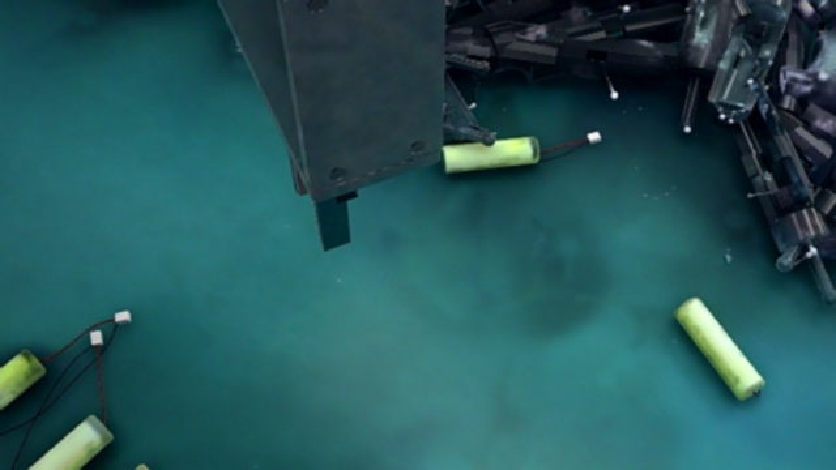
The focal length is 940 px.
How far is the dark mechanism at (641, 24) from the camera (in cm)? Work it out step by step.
True size ≈ 6.8 cm
Edges: (565, 29), (684, 22)
Apparent size = √((684 - 565)² + (29 - 22)²) = 119 px
Depth = focal length · true size / apparent size = 940 · 6.8 / 119 = 53.7 cm
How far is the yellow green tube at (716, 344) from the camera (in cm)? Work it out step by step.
True size ≈ 5.4 cm
Edges: (683, 302), (756, 396)
Apparent size = √((756 - 683)² + (396 - 302)²) = 119 px
Depth = focal length · true size / apparent size = 940 · 5.4 / 119 = 42.7 cm
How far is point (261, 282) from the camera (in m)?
0.467
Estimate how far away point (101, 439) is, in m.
0.408
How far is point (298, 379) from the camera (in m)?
0.440
